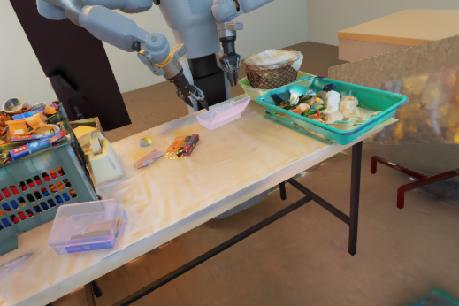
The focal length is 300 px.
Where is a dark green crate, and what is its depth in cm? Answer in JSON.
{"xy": [1, 178], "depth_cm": 71.2}
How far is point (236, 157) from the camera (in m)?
0.98
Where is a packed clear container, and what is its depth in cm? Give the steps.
Pixel: (88, 225)
Edge pixels: (84, 202), (89, 251)
Apparent size = √((89 − 84)² + (251 − 202)²) = 49 px
Actual size ≈ 12.0 cm
Depth = focal length × actual size ÷ apparent size = 300 × 12.0 ÷ 49 = 73.5 cm
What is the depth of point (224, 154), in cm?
101.6
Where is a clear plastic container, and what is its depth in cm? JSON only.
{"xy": [218, 117], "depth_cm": 111.5}
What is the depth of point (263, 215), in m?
1.72
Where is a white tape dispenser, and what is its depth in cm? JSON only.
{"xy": [102, 170], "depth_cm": 97.5}
